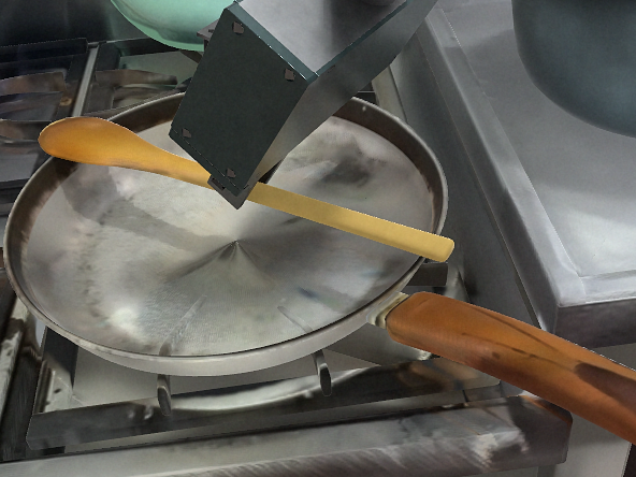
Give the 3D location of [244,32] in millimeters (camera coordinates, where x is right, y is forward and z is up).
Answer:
(-28, 318, 79)

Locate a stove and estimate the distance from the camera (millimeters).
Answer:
(212, 407), 433 millimeters

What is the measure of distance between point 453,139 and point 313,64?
346mm

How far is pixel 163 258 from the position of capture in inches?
20.33

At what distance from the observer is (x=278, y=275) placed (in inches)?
19.55

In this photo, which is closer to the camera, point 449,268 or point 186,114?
point 186,114

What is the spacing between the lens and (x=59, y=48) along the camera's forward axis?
810 millimetres

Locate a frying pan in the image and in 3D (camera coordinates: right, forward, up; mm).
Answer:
(110, 247), at (-132, 528, -6)

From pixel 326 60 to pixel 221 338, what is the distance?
0.194 meters

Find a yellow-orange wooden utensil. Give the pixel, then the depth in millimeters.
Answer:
[86, 147], 540 millimeters

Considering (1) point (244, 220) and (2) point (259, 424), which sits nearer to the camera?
(2) point (259, 424)

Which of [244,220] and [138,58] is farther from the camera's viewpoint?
[138,58]

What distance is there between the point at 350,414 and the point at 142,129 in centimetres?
26.2

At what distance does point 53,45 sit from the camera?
81.5 centimetres

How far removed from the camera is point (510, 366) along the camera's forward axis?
352mm

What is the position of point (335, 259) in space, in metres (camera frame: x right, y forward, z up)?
(0.011, 0.504, -0.013)

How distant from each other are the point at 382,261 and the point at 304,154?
12.9cm

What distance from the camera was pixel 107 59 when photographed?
31.21 inches

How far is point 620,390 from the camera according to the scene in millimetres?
326

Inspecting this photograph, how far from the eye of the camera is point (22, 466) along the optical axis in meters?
0.427
